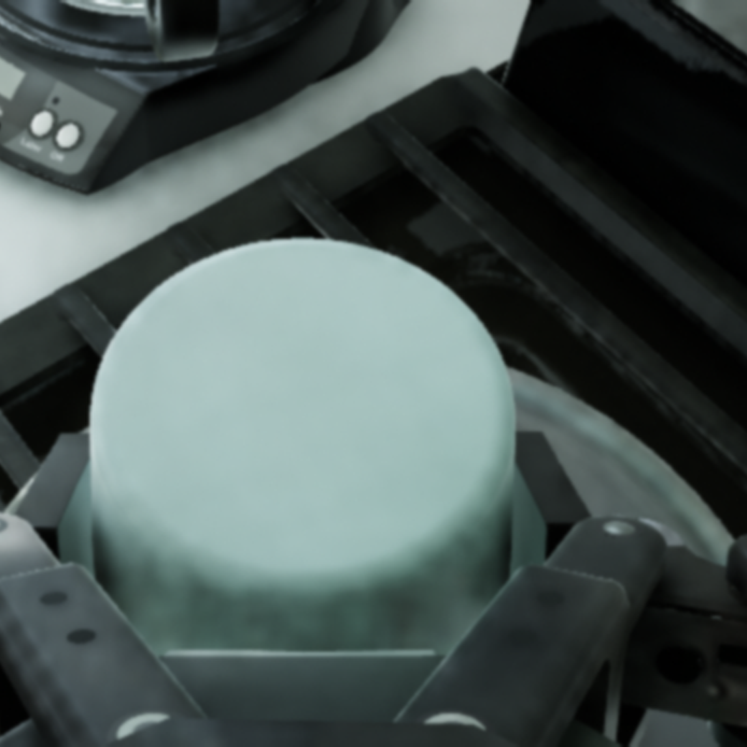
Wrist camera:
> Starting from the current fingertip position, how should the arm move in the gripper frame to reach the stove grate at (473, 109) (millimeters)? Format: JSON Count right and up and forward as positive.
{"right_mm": 74, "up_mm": 40, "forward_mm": 333}
